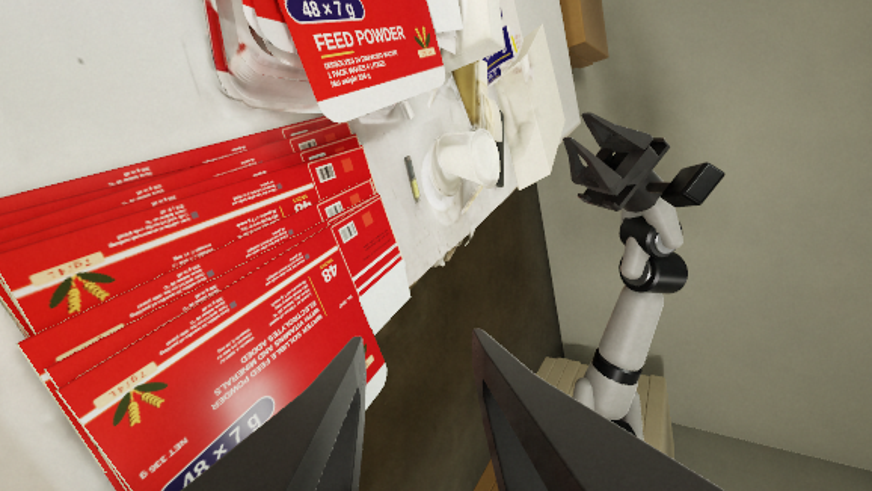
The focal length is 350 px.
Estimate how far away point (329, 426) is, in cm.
6.9
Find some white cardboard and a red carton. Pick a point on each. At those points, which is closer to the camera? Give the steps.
White cardboard: at (527, 120), depth ≈ 78.4 cm
Red carton: at (118, 253), depth ≈ 24.4 cm
Depths: 24.4 < 78.4
Answer: red carton
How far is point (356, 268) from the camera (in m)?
0.402
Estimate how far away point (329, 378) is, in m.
0.081
